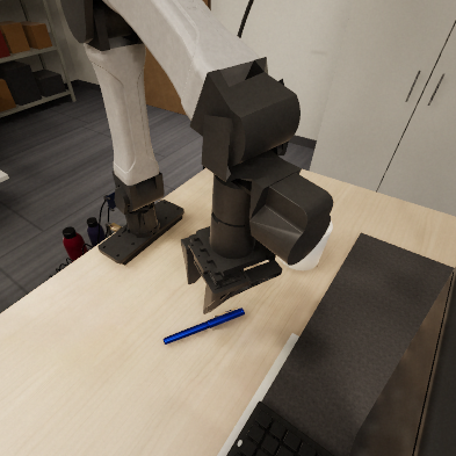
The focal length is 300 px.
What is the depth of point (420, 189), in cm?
174.0
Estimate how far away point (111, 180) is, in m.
2.200
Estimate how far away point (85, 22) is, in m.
0.325
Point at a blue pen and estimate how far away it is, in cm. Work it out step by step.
Pixel: (169, 339)
Edge pixels: (163, 342), (208, 324)
Span in pixels = sqrt((208 - 163)**2 + (342 - 324)**2) = 48 px
Physical span ~ 7.5 cm
Distance = focal length * physical span / span in pixels = 300 * 7.5 / 48 = 46.9 cm
